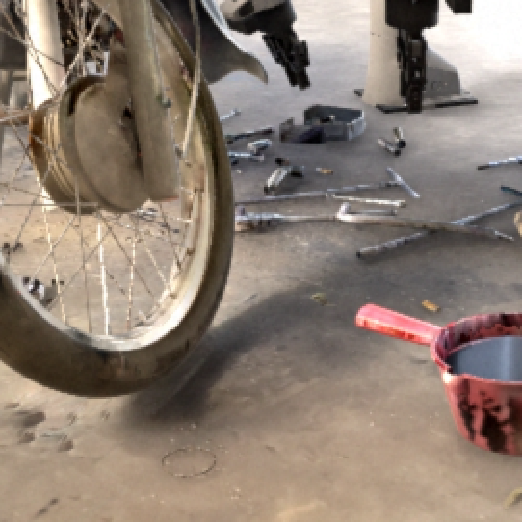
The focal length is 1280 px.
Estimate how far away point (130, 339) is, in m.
1.364
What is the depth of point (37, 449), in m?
1.293
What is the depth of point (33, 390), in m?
1.413
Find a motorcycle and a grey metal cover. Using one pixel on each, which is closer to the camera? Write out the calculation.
Motorcycle: at (106, 151), depth ≈ 135.6 cm
Grey metal cover: at (353, 116), depth ≈ 241.1 cm
Comparison: 135.6 < 241.1
Answer: motorcycle
